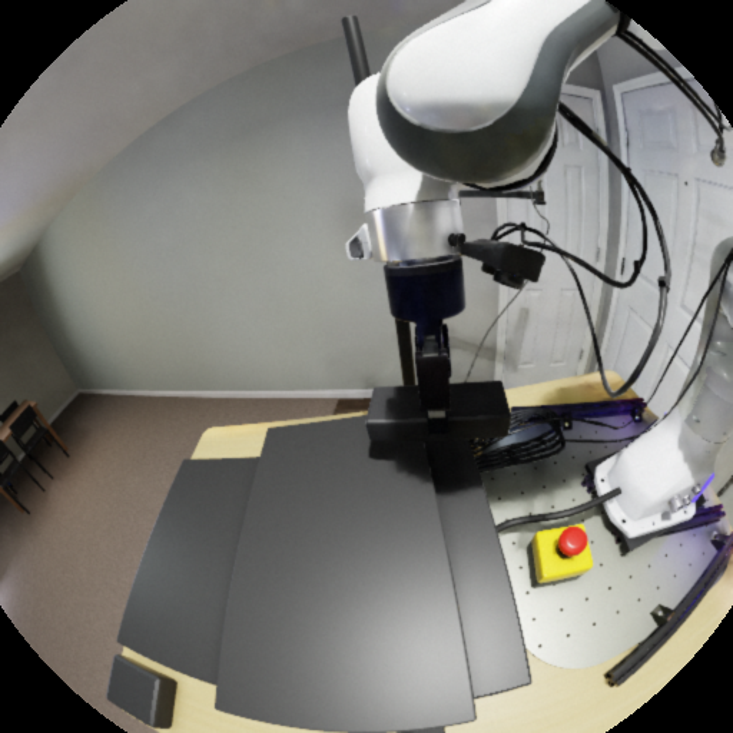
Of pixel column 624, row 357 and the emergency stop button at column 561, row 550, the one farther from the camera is pixel column 624, row 357.
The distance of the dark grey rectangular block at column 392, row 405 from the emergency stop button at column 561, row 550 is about 27 cm.
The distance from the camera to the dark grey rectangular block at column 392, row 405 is 34 cm.
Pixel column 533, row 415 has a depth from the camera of 50 cm.
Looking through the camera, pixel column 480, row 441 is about 50 cm away.
